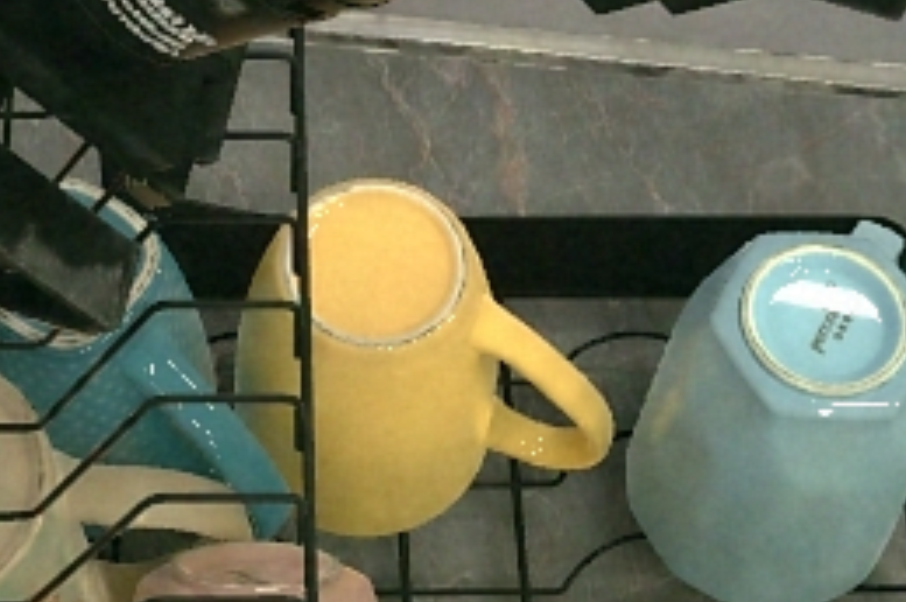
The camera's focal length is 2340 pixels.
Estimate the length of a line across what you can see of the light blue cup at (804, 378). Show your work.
True size ~ 12.3 cm
Opposite edges: (715, 597), (868, 221)
Apparent size = sqrt((868 - 715)**2 + (597 - 221)**2) = 406 px
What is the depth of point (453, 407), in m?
0.676
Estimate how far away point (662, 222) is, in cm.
73.9
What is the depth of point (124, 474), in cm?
64.0
